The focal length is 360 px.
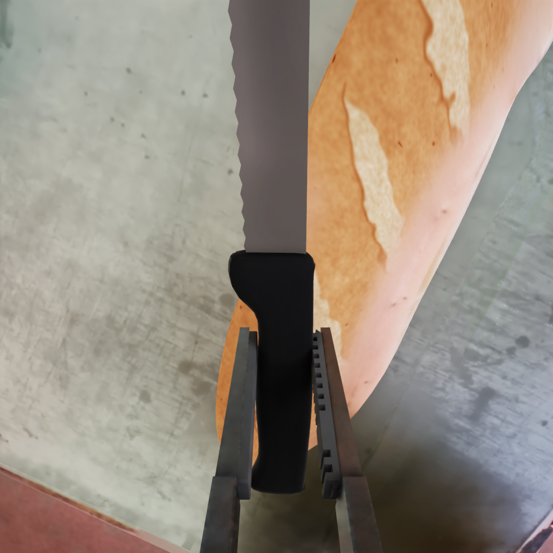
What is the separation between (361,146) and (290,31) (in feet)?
0.286

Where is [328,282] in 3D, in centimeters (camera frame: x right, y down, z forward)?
(2.7, 0.3, 18.4)

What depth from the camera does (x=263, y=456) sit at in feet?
0.497

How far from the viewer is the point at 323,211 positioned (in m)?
0.177

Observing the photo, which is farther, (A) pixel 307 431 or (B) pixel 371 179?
(B) pixel 371 179

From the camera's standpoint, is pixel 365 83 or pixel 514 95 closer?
pixel 365 83

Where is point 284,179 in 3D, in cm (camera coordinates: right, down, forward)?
(0.2, -2.9, 10.5)

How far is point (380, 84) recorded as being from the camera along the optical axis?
6.39 inches

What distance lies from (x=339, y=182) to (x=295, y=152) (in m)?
0.076

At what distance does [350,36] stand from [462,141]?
0.244 ft

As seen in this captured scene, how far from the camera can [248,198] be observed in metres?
0.107

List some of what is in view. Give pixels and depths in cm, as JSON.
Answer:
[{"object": "black handled bread knife", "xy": [280, 211], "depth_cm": 10.9}]

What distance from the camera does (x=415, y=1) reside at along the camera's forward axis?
0.155m

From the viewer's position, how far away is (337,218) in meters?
0.176

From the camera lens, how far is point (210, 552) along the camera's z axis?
7.8 centimetres

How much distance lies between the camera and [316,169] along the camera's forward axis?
0.176 meters

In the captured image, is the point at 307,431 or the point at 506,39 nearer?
the point at 307,431
